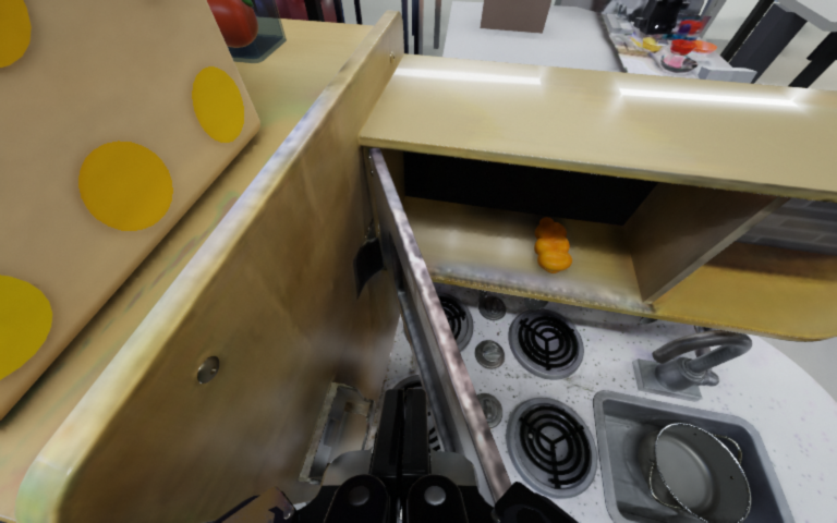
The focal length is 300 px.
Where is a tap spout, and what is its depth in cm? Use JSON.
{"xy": [738, 348], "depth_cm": 39.2}
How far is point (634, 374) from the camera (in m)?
0.54
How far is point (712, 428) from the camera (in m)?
0.52
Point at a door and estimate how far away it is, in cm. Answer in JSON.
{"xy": [443, 359], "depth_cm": 14.5}
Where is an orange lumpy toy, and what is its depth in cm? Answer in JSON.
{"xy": [546, 234], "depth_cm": 37.3}
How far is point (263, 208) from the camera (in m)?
0.13
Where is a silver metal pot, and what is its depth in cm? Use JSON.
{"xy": [683, 472], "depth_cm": 50.8}
